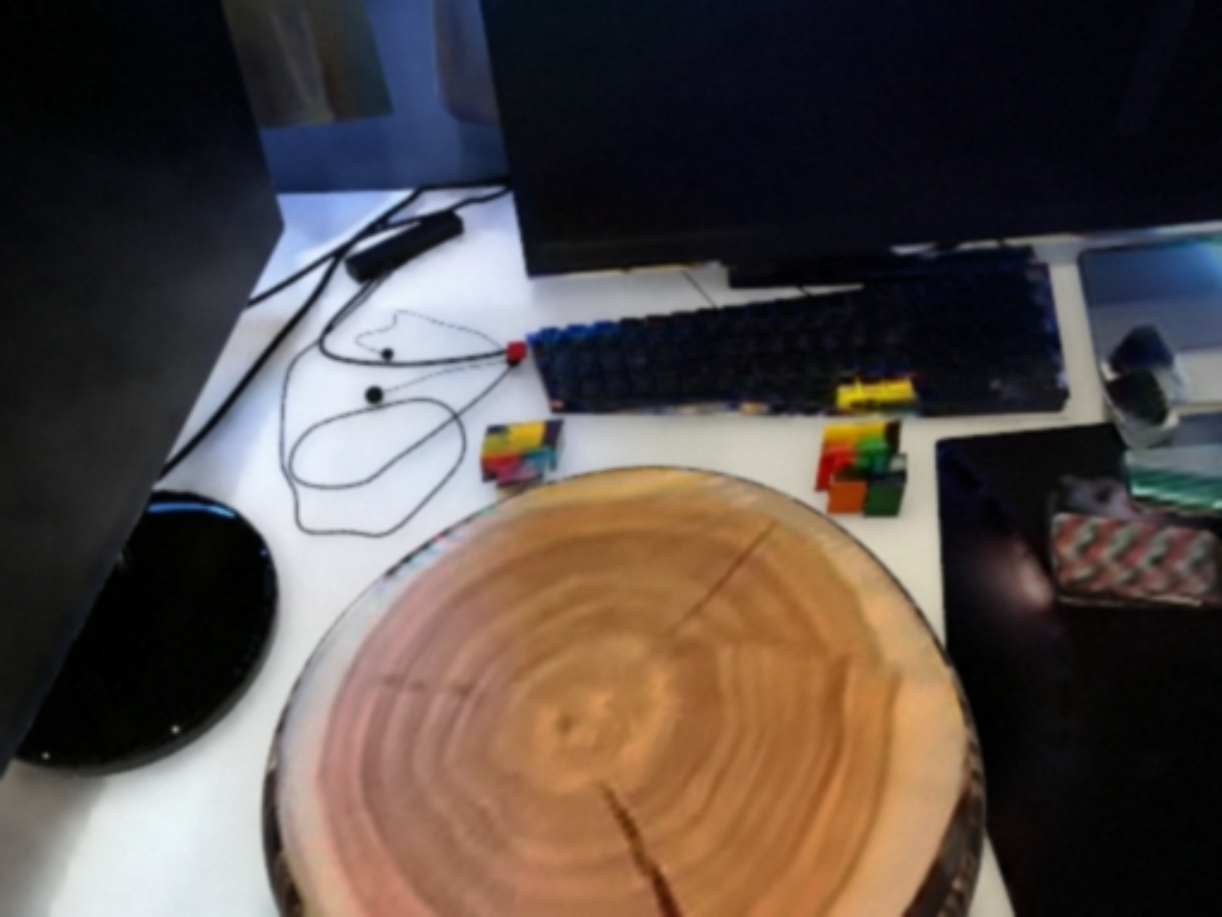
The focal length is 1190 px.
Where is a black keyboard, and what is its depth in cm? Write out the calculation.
Location: (767, 345)
Edges: (549, 406), (1061, 340)
Span in the image = sqrt((1061 - 549)^2 + (406 - 340)^2) = 516 px
Physical span: about 38.6 cm
Distance from the camera = focal length * physical span / span in the image = 1190 * 38.6 / 516 = 89.0 cm
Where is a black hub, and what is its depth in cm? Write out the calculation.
Location: (361, 273)
Edges: (346, 274), (462, 217)
Span in the image = sqrt((462 - 346)^2 + (274 - 217)^2) = 129 px
Physical span: about 11.0 cm
Distance from the camera = focal length * physical span / span in the image = 1190 * 11.0 / 129 = 101.5 cm
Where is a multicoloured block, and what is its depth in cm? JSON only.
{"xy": [860, 445], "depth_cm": 78.2}
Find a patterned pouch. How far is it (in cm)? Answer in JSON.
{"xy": [1099, 552], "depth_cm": 74.7}
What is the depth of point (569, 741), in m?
0.596
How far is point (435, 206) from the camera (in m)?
1.040
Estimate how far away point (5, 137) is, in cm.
52.0
